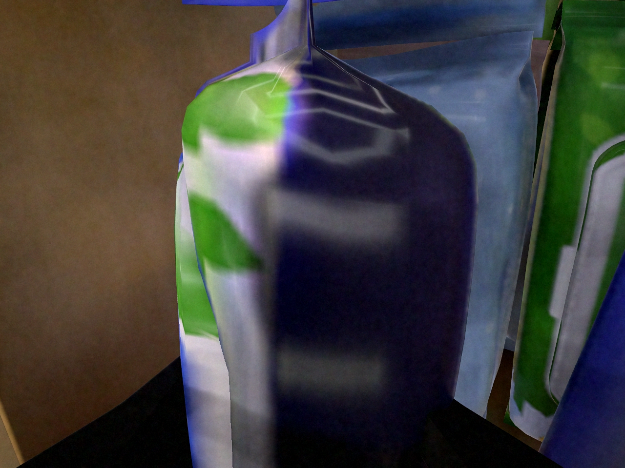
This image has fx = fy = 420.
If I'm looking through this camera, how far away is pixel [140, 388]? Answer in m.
Estimated at 0.081 m.

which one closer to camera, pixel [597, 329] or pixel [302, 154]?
Pixel [302, 154] is in front.

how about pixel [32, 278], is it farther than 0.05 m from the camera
yep

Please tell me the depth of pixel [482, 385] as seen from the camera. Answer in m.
It's 0.175 m away.

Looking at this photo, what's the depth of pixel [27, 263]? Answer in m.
I'd estimate 0.109 m.

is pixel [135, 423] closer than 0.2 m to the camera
yep

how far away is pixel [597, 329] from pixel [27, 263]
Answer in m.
That's roughly 0.158 m.

